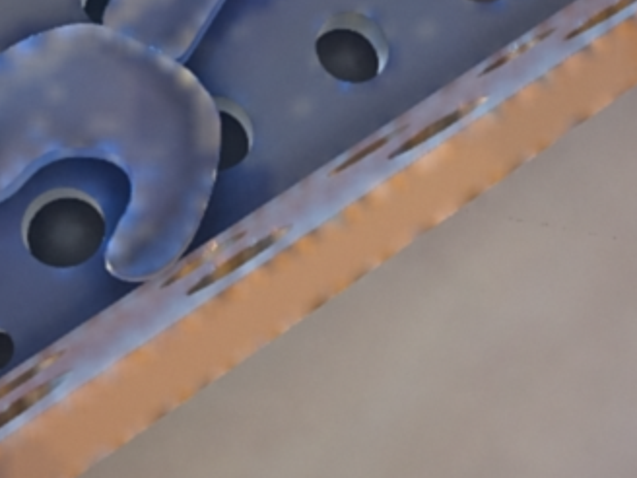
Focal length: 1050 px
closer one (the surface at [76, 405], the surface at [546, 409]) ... surface at [76, 405]
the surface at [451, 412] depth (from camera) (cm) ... 23
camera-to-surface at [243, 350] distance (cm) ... 12
